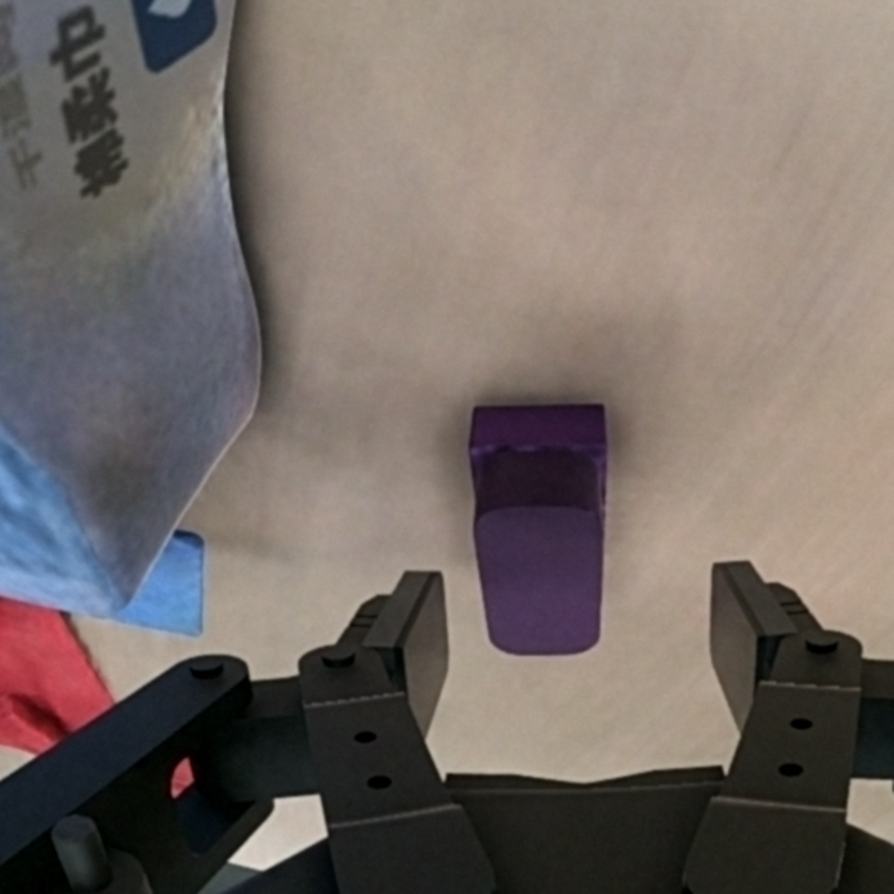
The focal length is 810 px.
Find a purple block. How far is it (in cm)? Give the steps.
Position in the image: (536, 478)
Edges: (473, 529), (604, 529)
Apparent size = 604 − 473 = 131 px
Actual size ≈ 2.9 cm
Distance from the camera = focal length × actual size / apparent size = 810 × 2.9 / 131 = 17.9 cm
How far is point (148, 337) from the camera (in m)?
0.14
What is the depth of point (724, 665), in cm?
13.6
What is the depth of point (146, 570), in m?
0.14
